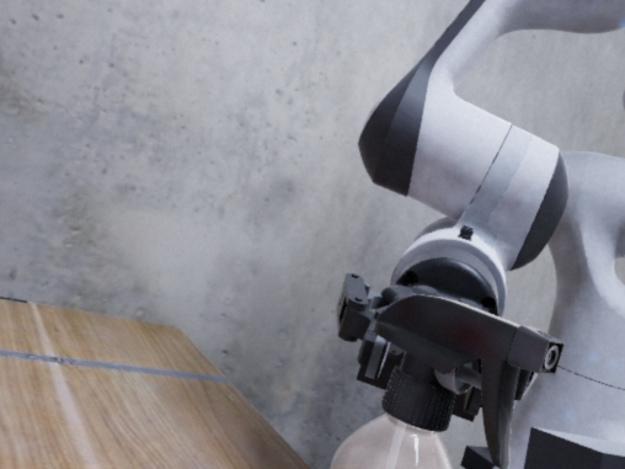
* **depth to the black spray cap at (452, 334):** 0.293 m
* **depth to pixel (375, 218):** 1.202 m
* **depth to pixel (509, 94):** 1.300 m
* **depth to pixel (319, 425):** 1.225 m
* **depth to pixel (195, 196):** 1.034 m
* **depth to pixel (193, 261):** 1.053 m
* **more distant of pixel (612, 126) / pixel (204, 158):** pixel (612, 126)
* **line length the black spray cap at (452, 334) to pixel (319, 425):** 0.981 m
